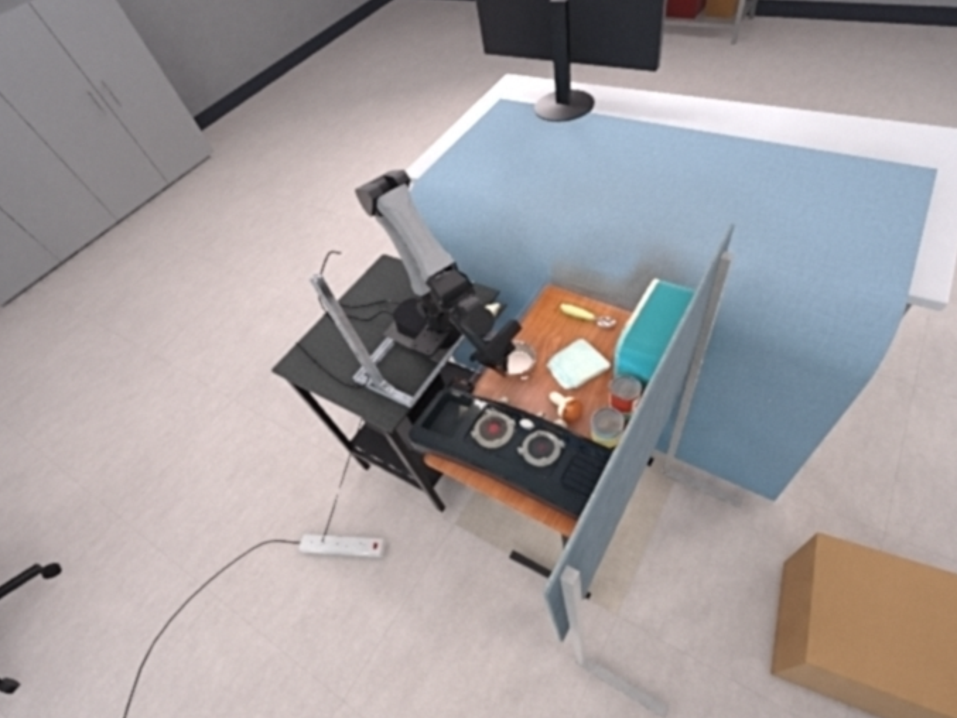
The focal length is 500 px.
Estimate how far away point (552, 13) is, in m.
1.445
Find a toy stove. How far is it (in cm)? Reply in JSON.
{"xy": [566, 478], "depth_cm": 98.5}
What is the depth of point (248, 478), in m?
1.948
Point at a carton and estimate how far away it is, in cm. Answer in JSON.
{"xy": [918, 652], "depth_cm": 110.5}
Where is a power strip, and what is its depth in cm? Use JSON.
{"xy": [347, 543], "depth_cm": 170.0}
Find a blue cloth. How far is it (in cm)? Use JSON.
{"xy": [583, 363], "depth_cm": 117.9}
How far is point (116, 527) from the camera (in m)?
1.907
